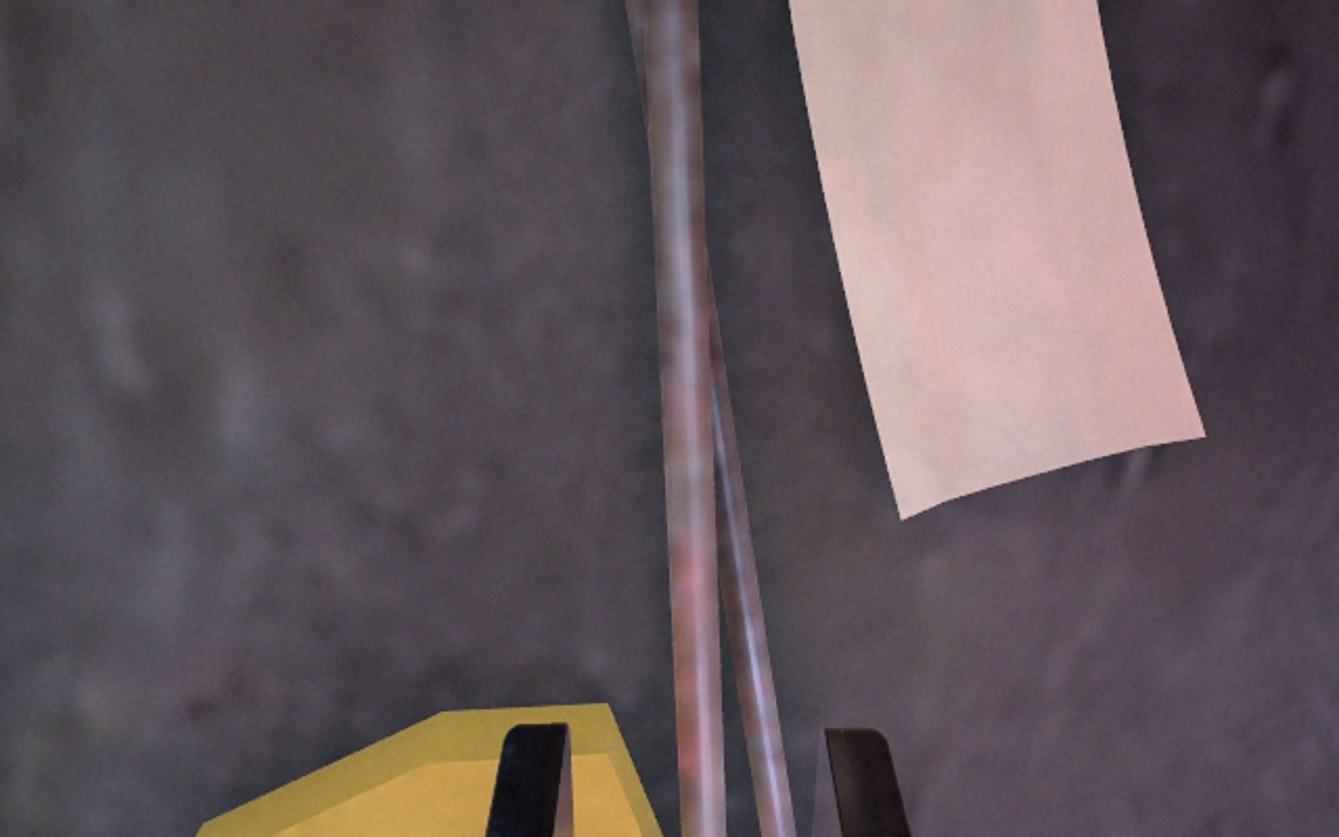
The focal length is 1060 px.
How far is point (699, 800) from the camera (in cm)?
15.6
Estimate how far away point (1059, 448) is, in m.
0.159
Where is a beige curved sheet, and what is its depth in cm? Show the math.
Pixel: (986, 126)
Endpoints: (839, 261), (1133, 188)
Size in the image = sqrt((1133 - 839)^2 + (261 - 188)^2) = 303 px
Actual size ≈ 4.3 cm
Depth = focal length * actual size / size in the image = 1060 * 4.3 / 303 = 15.0 cm
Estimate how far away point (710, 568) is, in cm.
14.7
